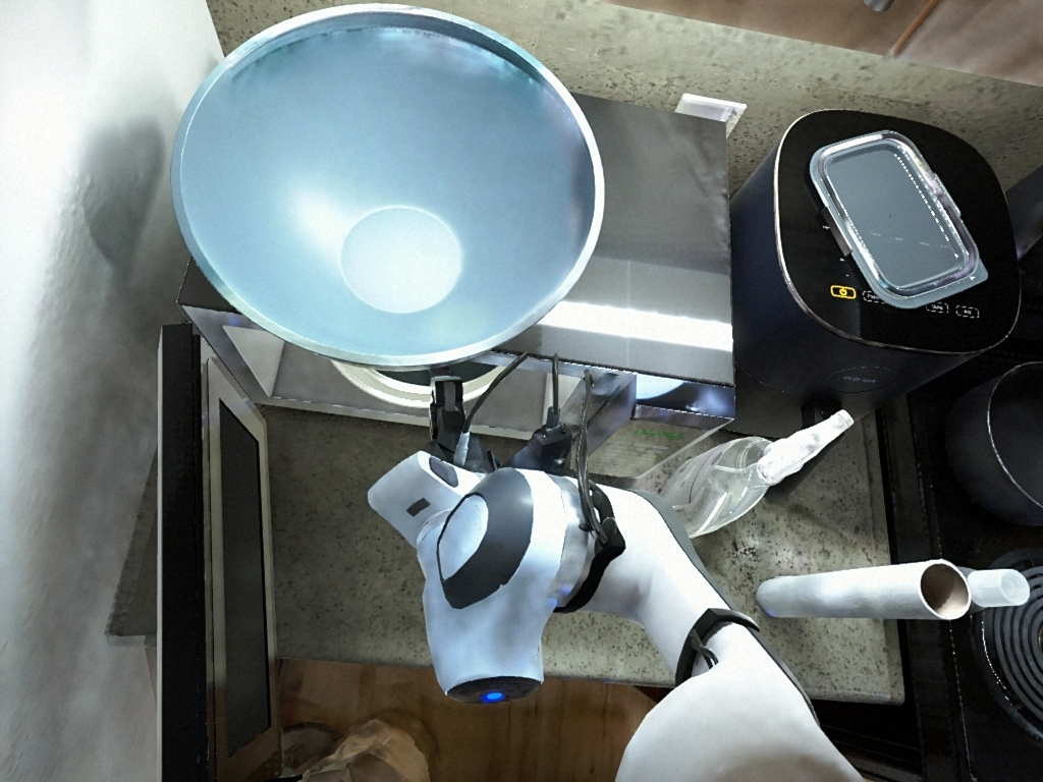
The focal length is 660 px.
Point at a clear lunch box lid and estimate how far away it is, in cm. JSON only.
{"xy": [903, 250], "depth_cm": 64.4}
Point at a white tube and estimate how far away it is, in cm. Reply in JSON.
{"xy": [877, 595], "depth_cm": 60.3}
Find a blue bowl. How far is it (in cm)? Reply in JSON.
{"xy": [302, 215], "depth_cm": 55.4}
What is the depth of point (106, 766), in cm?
65.6
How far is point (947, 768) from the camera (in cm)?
73.5
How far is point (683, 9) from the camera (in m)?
0.295
